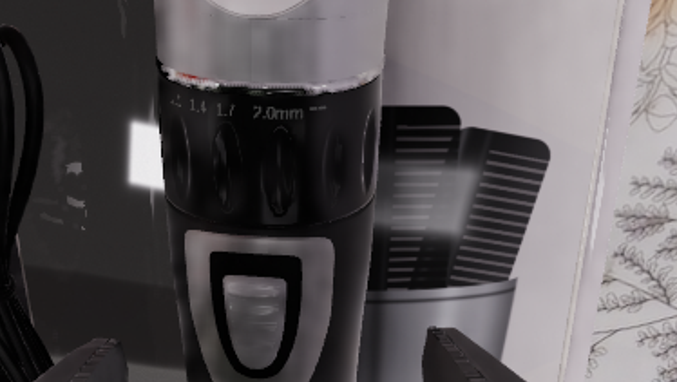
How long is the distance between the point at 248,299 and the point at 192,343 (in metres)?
0.02

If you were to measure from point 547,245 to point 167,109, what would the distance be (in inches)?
3.52

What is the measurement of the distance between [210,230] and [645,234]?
162 mm

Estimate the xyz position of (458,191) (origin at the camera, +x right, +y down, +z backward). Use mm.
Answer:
(24, 0, -181)

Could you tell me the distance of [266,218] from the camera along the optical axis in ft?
0.44

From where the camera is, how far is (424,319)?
0.631 feet

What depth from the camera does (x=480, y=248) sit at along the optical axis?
0.19m

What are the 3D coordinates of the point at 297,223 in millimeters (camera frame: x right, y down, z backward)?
(-6, 5, -136)

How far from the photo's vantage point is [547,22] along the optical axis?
0.17 metres

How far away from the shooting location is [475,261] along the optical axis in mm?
187

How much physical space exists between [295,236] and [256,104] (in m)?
0.02

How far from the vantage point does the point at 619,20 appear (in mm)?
169

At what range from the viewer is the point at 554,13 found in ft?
0.55

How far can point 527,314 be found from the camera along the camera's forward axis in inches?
7.63

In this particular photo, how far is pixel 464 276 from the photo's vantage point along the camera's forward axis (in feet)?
0.62

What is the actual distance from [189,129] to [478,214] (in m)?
0.07

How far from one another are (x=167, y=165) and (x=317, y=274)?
0.096 feet

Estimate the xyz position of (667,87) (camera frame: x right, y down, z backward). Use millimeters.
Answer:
(86, -27, -241)
